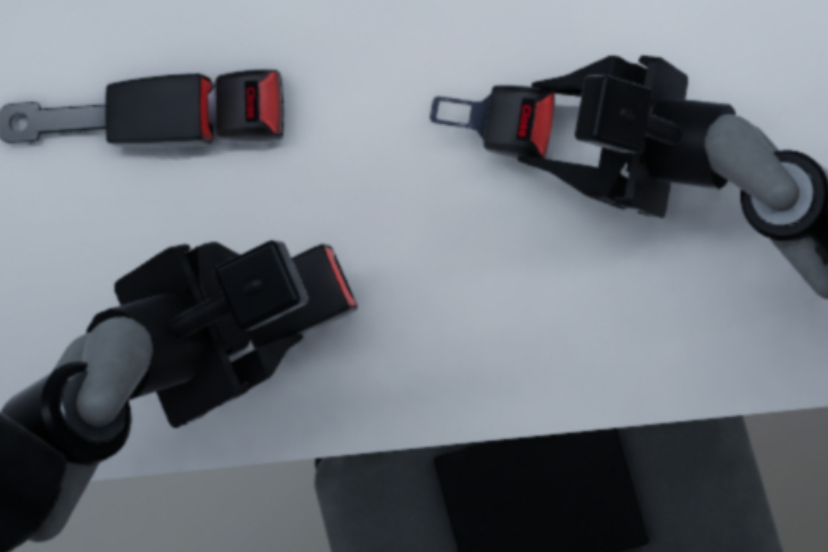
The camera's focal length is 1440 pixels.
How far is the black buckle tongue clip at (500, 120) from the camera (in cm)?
103.0
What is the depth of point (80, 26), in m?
1.07
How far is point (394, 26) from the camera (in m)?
1.07
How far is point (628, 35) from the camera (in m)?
1.06
